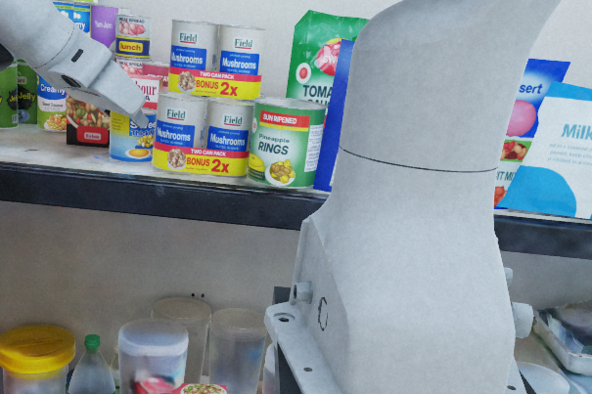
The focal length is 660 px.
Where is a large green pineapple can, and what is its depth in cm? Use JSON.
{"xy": [281, 145], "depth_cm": 95.4}
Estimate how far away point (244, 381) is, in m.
1.39
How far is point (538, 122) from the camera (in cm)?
96.5
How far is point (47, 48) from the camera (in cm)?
89.9
